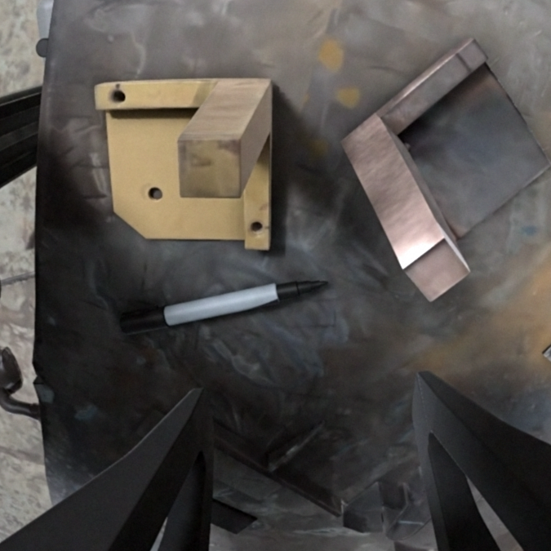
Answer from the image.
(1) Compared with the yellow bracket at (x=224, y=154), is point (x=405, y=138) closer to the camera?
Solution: no
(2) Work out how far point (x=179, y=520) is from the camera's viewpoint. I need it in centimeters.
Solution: Roughly 9.3 cm.
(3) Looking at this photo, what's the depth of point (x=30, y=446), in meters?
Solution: Roughly 1.671 m.
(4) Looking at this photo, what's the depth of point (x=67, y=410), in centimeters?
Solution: I'd estimate 44.1 cm.
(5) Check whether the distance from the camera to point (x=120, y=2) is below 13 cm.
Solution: no
